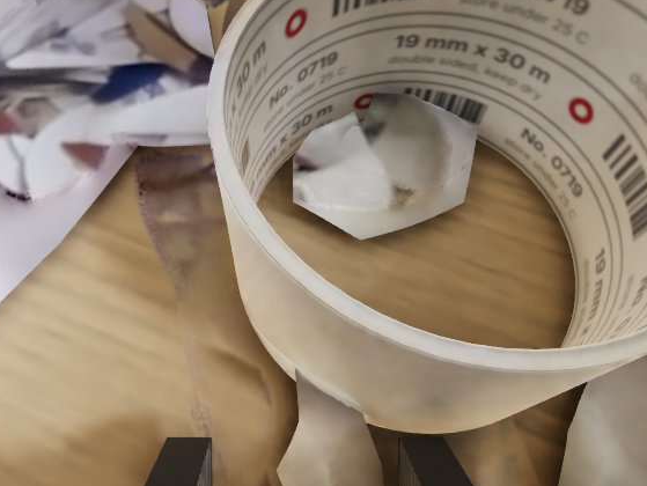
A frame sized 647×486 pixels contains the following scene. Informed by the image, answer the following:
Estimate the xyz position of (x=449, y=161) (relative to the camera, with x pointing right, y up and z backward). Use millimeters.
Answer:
(32, 21, -138)

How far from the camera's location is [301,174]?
12.9 centimetres

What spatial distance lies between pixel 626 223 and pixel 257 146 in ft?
0.263

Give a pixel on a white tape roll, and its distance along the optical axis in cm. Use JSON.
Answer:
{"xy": [427, 6], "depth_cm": 11.9}

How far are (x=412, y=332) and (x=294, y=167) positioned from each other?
0.069 m

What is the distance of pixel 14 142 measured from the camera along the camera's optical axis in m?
0.136

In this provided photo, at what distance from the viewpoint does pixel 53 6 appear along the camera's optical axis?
15.0 centimetres

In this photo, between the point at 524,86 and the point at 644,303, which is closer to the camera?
the point at 644,303

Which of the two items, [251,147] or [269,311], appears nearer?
[269,311]

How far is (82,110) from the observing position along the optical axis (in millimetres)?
143

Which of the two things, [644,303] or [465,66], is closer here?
[644,303]

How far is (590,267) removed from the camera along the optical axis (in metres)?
0.128

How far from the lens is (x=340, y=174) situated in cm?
12.9

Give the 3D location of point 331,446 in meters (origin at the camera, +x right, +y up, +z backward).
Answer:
(0.001, -0.038, -0.103)

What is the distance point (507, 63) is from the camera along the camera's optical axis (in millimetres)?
128

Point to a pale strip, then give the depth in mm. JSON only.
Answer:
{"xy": [332, 443], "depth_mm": 104}

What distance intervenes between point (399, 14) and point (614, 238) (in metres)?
0.068

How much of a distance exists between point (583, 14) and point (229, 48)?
0.073 metres

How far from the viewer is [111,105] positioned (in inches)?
5.71
